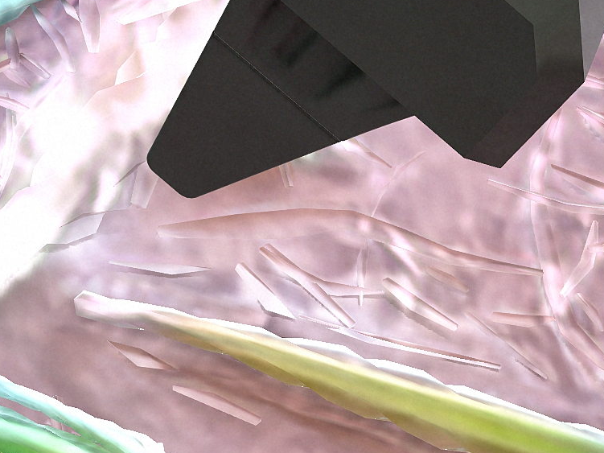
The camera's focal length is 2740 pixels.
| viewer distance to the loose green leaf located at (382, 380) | 846 mm |
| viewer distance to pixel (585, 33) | 382 mm |
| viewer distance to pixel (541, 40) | 375 mm |
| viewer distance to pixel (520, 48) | 376 mm |
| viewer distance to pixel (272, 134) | 464 mm |
